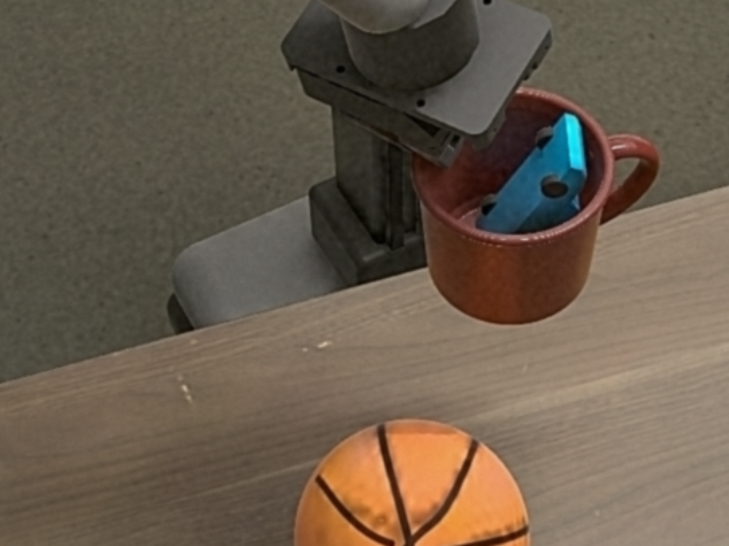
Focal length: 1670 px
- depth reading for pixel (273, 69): 2.3 meters
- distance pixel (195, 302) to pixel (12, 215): 0.4 meters
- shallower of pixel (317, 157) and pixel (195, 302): pixel (195, 302)
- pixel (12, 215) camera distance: 2.2 meters
